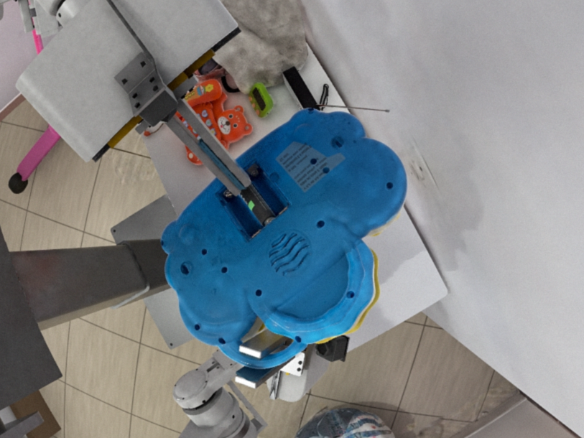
Operator: how far between the blue toy at (x=325, y=197) and the green digital timer at (x=263, y=99)
Report lengths in centimetres. Return JSON.
Robot: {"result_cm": 52.3}
Operator: Work out how far the pink curved bar at (x=52, y=141) is from the camera's viewpoint. Report lengths in centimetres. Return JSON.
Robot: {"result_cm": 178.8}
Operator: In this picture, how far from the camera is the surface at (x=47, y=250) in centimetres? Return JSON.
Robot: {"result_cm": 58.9}
